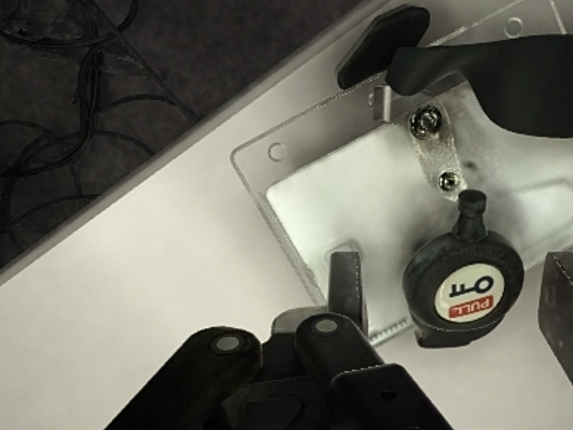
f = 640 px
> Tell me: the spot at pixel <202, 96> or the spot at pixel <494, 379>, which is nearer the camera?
The spot at pixel <494, 379>
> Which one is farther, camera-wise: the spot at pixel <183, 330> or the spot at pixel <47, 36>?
The spot at pixel <47, 36>
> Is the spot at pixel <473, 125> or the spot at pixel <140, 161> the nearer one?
The spot at pixel <473, 125>
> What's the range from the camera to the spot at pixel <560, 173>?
16.9cm
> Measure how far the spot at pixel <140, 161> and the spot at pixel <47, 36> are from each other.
20.4cm
